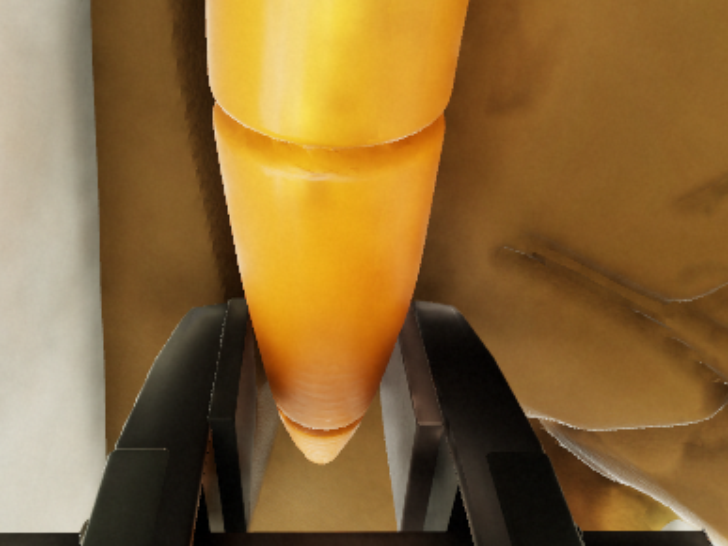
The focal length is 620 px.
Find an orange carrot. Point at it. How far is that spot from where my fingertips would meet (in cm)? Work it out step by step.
Where the fingertips would meet: at (319, 364), depth: about 11.4 cm
Orange carrot: at (311, 179), depth: about 7.0 cm
Ahead = object depth - fingertip depth = 7.0 - 11.4 = -4.4 cm
Right of the fingertips: about -0.2 cm
Down from the fingertips: about -3.1 cm
Distance = sqrt(ahead^2 + right^2 + down^2) = sqrt((-4.4)^2 + (-0.2)^2 + (-3.1)^2) = 5.4 cm
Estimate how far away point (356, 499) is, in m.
0.181
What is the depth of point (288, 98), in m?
0.064
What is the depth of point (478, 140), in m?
0.108
